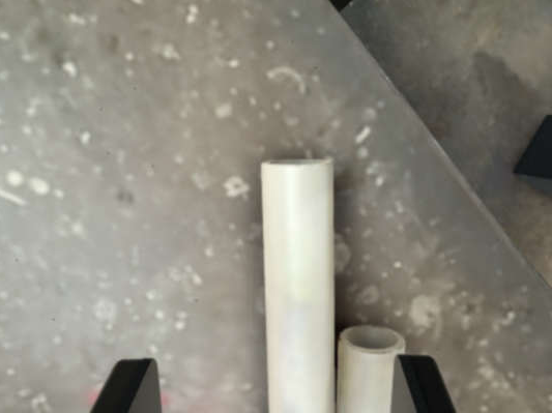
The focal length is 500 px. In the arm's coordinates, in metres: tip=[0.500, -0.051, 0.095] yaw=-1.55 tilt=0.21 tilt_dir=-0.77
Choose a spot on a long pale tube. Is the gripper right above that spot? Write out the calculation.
Long pale tube: pixel (295, 281)
Where the gripper would land: (252, 277)
Gap right in the image ≈ 0.012 m
Gap up in the image ≈ 0.006 m
Image right, in the arm's axes = (cos(yaw), sin(yaw)) = (cos(-1.55), sin(-1.55)) = (0.021, -1.000)
Image up, in the arm's axes = (-sin(yaw), cos(yaw)) = (1.000, 0.021)
Move = gap right * image right + gap up * image up = 0.012 * (0.021, -1.000) + 0.006 * (1.000, 0.021) = (0.006, -0.012) m
Goal = tip + move = (0.500, -0.051) + (0.006, -0.012) = (0.506, -0.063) m
Length of the move = sqrt(0.006^2 + (-0.012)^2) = 0.013 m
Lined up (within 0.02 m)? 0.013 < 0.02, so yes
